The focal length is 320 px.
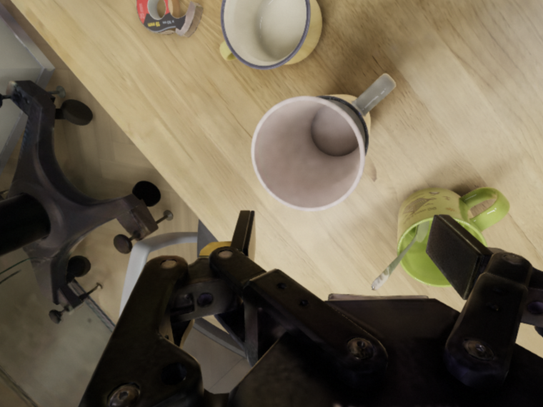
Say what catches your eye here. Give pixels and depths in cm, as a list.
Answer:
- tape dispenser (170, 16): 42.6 cm
- cup (369, 103): 30.3 cm
- spoon (384, 275): 32.1 cm

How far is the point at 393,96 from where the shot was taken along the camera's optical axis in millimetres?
387

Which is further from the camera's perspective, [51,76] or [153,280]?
[51,76]

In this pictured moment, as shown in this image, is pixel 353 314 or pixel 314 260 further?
pixel 314 260

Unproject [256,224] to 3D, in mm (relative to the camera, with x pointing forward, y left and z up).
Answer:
(522, 24, -34)

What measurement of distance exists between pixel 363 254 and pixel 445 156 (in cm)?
17.5

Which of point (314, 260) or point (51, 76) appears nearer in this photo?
point (314, 260)

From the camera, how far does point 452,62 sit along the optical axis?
35.5cm

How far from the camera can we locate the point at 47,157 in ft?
4.305

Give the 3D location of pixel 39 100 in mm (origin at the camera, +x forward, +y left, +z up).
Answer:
(1198, 861, 383)

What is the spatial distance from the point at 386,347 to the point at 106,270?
6.572ft

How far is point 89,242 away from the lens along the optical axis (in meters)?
1.767

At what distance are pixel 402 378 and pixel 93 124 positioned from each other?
5.429 feet

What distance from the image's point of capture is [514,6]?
1.053 ft

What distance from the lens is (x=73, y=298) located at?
168.4cm

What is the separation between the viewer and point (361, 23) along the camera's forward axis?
1.216 feet

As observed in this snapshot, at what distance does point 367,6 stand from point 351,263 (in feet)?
1.106

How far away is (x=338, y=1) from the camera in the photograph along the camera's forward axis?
370 mm
